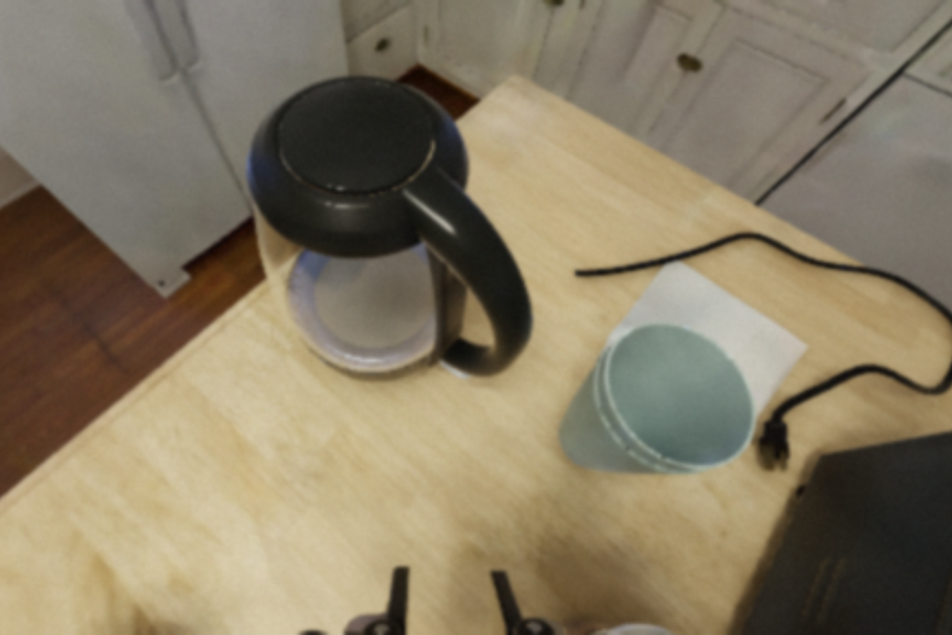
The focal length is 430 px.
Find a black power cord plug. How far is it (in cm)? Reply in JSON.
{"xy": [779, 428], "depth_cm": 37.4}
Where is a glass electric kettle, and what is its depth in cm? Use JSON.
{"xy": [375, 263], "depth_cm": 23.4}
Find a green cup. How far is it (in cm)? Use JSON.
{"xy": [679, 371], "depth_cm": 30.2}
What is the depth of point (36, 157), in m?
0.882
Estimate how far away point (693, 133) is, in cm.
133.2
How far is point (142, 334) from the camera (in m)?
1.368
